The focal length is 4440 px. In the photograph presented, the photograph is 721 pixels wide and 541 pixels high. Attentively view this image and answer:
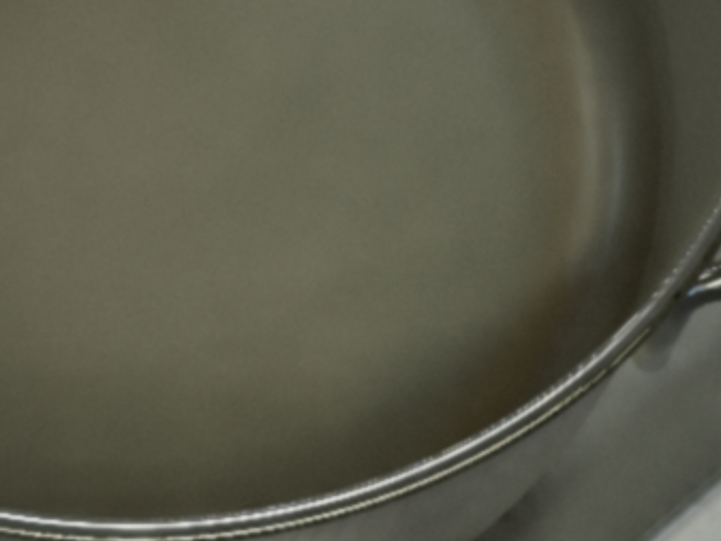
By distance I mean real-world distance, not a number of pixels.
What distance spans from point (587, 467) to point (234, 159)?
50 millimetres

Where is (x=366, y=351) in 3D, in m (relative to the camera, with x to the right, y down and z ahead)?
(0.001, 0.009, 0.467)

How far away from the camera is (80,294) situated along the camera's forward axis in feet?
1.529

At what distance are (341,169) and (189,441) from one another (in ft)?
0.115

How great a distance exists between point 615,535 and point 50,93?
7.7 centimetres

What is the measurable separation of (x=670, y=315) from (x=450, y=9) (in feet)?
0.239

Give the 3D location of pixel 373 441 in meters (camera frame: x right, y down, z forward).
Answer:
(0.001, 0.018, 0.463)

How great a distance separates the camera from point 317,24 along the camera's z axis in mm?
480

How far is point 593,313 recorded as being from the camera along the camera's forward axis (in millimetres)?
467

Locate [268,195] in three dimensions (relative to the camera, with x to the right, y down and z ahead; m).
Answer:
(-0.010, -0.008, 0.472)

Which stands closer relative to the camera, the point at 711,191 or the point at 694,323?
the point at 711,191

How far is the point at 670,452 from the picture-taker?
46.6 centimetres

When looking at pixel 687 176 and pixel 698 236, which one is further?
pixel 687 176

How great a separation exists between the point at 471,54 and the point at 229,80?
0.026 metres

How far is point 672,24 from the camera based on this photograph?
46.4 cm

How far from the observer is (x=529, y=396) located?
1.524ft

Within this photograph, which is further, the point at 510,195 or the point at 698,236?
the point at 510,195

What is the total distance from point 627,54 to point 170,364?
6.0 centimetres

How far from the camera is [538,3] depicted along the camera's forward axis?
48.3cm

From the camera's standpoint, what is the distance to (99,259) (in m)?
0.468

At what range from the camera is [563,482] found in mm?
464
